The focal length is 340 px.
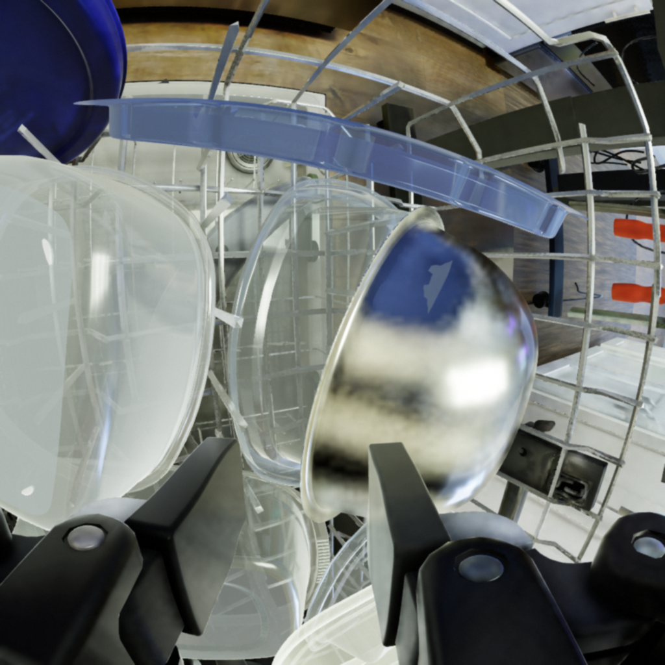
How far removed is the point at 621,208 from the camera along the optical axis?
0.762ft

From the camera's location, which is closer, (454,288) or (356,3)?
(454,288)

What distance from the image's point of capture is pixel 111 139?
41.6 cm

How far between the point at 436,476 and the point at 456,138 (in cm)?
61.9

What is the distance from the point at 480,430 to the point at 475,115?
1.201 m

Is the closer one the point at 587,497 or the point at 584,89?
the point at 587,497

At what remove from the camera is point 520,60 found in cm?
81.4

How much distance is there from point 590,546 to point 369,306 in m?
0.494

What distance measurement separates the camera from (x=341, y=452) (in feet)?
0.420

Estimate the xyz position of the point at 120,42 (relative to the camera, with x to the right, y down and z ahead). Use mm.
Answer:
(-76, -104, 74)

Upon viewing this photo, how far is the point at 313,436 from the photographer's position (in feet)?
0.420

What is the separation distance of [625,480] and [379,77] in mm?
712

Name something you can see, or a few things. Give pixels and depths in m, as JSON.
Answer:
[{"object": "blue plastic container lid", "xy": [300, 130], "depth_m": 0.060}, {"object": "silver bowl", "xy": [465, 357], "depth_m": 0.120}]

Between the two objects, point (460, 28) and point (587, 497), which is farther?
point (587, 497)

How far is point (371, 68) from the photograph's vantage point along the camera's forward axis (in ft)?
2.469

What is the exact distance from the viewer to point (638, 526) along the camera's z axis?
0.023m

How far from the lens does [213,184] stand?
1.674 ft

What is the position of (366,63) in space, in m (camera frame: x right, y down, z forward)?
(0.095, -0.745, 0.743)
